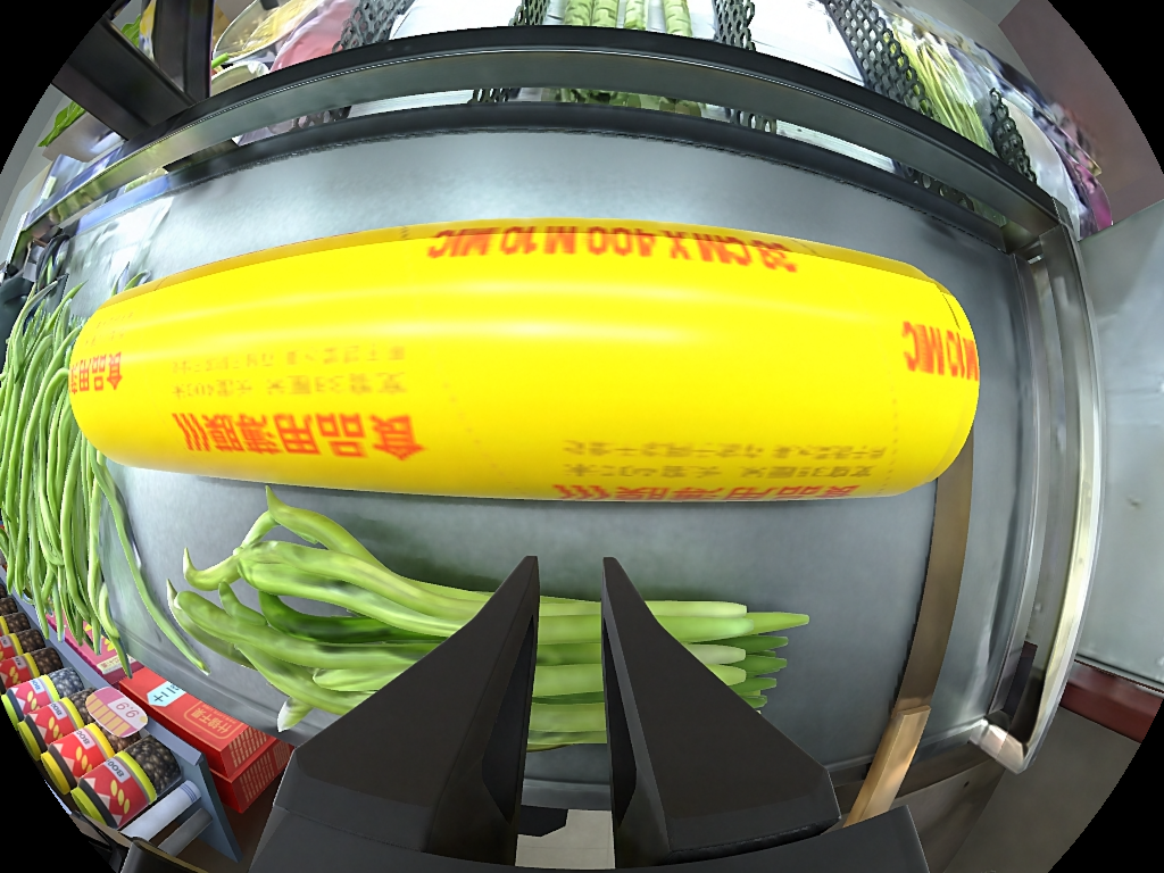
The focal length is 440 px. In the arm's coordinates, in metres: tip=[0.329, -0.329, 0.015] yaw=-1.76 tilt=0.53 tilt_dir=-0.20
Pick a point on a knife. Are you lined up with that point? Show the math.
Knife: at (916, 692)
Going straight down, the gripper lands at: (574, 529)
Offset right in the picture ≈ 0.198 m
Offset up in the picture ≈ -0.107 m
Picture right, in the arm's axes = (cos(yaw), sin(yaw)) = (cos(-1.76), sin(-1.76)) = (-0.188, -0.982)
Picture up, in the arm's axes = (-sin(yaw), cos(yaw)) = (0.982, -0.188)
Move = offset right * picture right + offset up * picture up = 0.198 * (-0.188, -0.982) + (-0.107) * (0.982, -0.188) = (-0.142, -0.174) m
New position = tip + move = (0.329, -0.329) + (-0.142, -0.174) = (0.187, -0.503) m
Distance to move = sqrt((-0.142)^2 + (-0.174)^2) = 0.225 m
Lined up (within 0.02 m)? 0.225 >= 0.02, so no
